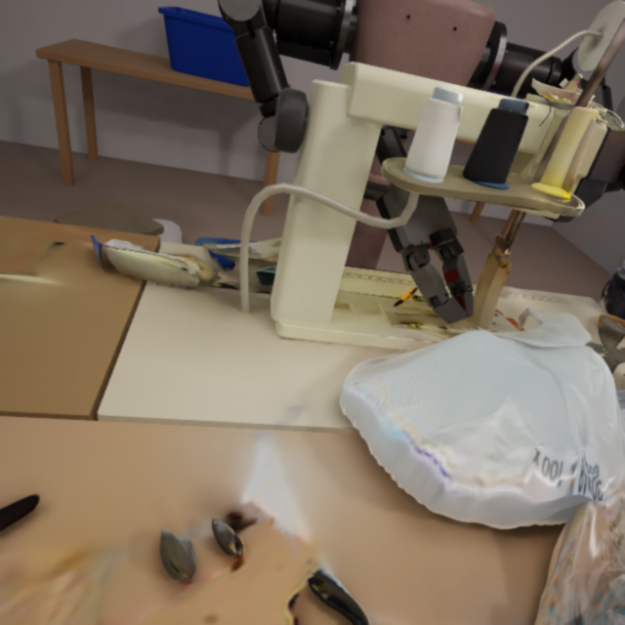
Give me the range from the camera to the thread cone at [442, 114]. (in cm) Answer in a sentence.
It's 52.7 cm away.
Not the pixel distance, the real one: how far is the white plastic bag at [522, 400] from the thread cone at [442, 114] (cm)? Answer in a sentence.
It's about 37.1 cm.
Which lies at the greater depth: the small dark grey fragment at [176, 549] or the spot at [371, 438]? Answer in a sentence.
The spot at [371, 438] is the more distant one.
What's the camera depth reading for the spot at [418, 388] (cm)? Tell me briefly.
Roughly 58.2 cm from the viewpoint.
